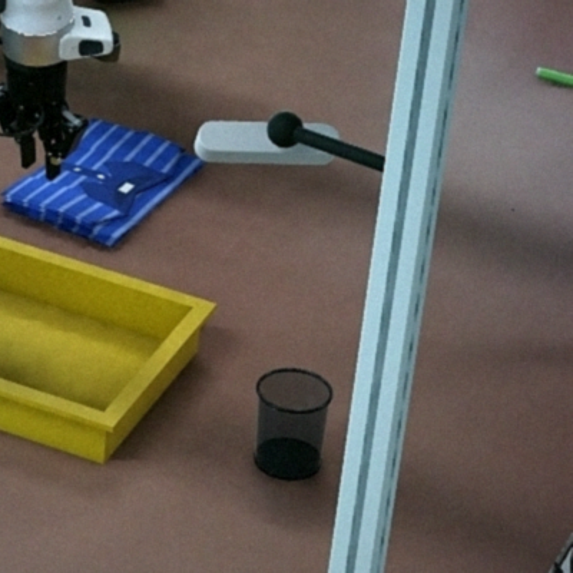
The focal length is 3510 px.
A grasp on the black pen holder at x=282, y=411 requires a jaw opening of about 0.3 ft.
In real life, the black pen holder at x=282, y=411 is about 0.4 ft long.
